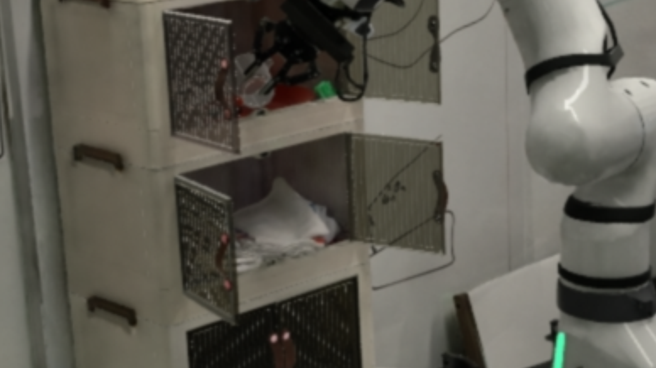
From where the picture was taken, the spot at [39, 211] is about 2.7m away.
By my estimate, the crumpled cloth located at [284, 218] is 2.8m from the camera.
Relative to the camera, the spot at [546, 86] sits at a depth of 1.9m.
